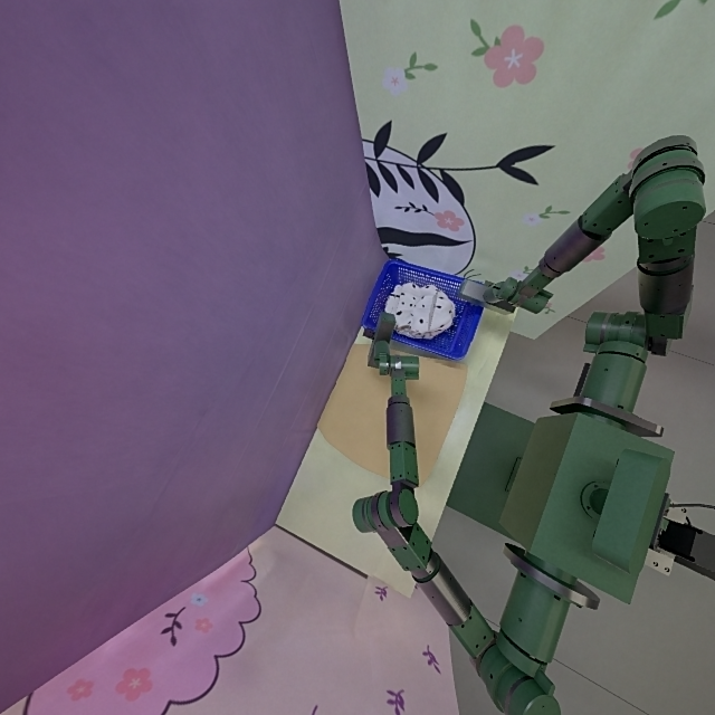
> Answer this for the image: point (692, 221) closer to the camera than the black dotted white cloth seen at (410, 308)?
Yes
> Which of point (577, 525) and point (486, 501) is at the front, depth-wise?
Point (577, 525)
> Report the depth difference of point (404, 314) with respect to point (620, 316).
33.0 cm
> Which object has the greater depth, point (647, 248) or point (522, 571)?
Point (522, 571)
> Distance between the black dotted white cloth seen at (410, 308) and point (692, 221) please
67.9 cm
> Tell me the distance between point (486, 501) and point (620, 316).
102.9 cm
